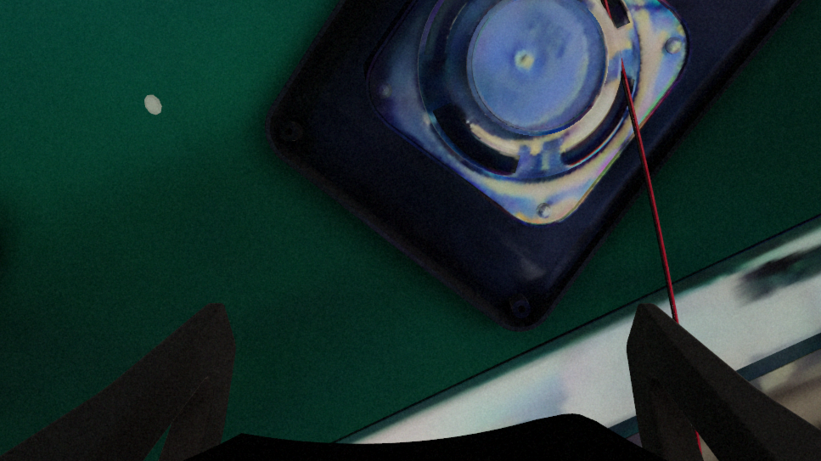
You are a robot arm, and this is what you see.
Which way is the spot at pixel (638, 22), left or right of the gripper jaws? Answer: Right.
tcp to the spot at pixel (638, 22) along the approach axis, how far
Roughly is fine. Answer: 6 in.
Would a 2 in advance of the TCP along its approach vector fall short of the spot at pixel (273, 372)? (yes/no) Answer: Yes.
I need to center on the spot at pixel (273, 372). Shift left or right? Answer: Left.
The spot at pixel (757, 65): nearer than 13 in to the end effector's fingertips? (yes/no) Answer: Yes.
